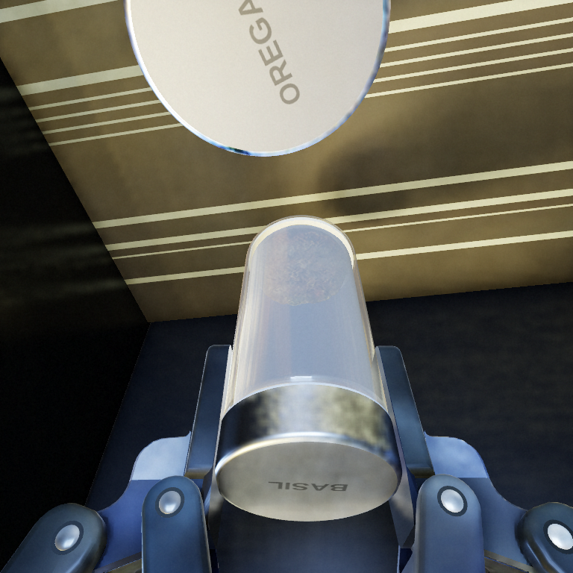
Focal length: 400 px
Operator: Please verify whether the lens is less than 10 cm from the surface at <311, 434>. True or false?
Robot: True.
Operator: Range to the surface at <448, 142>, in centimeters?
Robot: 17.3 cm.
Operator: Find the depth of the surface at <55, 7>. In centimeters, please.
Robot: 14.3 cm.
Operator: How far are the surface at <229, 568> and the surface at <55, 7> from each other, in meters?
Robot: 0.211 m.
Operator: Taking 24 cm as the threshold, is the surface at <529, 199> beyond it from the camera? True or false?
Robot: False.
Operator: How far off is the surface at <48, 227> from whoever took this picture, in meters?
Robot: 0.171 m.
